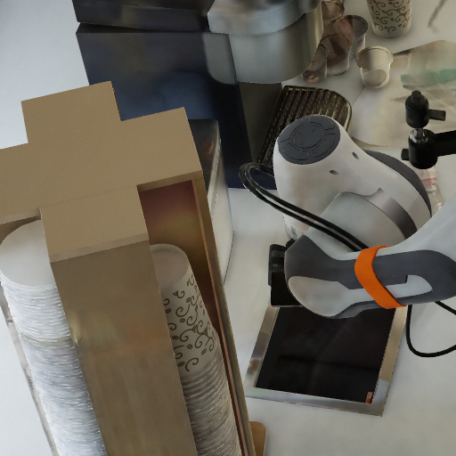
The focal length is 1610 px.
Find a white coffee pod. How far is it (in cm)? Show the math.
Position in the image: (376, 64)
Endpoints: (374, 46), (374, 88)
Apparent size = 88 - 46 = 42 px
Physical size ~ 6.3 cm
Distance = focal length * physical size / apparent size = 1610 * 6.3 / 42 = 241.5 cm
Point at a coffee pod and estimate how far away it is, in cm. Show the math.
Position in the image: (334, 68)
Endpoints: (333, 32), (342, 73)
Apparent size = sqrt((342 - 333)**2 + (73 - 32)**2) = 42 px
Physical size ~ 6.4 cm
Distance = focal length * physical size / apparent size = 1610 * 6.4 / 42 = 245.3 cm
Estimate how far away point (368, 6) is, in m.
2.458
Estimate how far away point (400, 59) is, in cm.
244.4
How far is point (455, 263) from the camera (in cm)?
152.5
